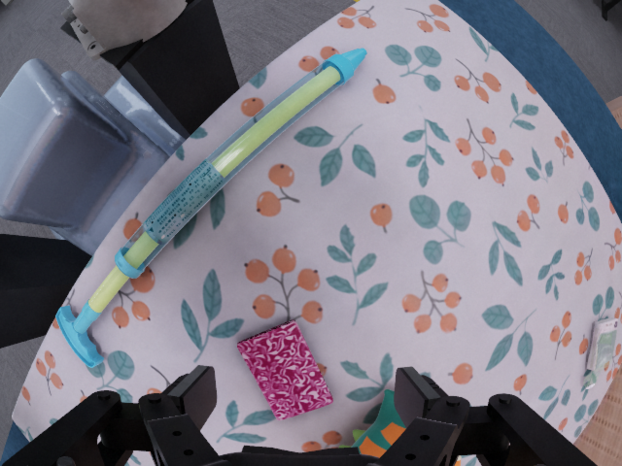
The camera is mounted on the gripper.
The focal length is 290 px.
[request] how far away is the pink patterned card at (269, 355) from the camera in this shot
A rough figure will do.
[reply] Approx. 24 centimeters
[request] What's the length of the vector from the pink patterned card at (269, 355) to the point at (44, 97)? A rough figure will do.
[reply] Approx. 43 centimeters
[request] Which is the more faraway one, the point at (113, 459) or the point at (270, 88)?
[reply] The point at (270, 88)
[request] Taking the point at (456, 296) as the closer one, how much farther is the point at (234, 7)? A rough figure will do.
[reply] Approx. 81 centimeters
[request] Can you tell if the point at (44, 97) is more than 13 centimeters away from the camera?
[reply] Yep
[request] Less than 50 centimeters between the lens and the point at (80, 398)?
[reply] Yep
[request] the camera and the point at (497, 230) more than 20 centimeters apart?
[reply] Yep
